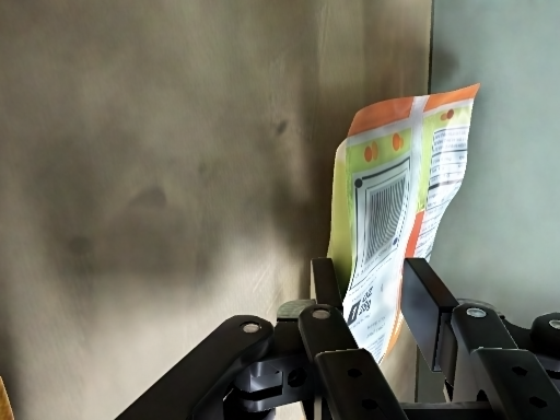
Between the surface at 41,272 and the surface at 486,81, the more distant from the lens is the surface at 486,81.
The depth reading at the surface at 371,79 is 204 millimeters.
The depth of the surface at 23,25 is 93 millimeters.
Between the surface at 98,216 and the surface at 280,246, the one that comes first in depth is the surface at 98,216.
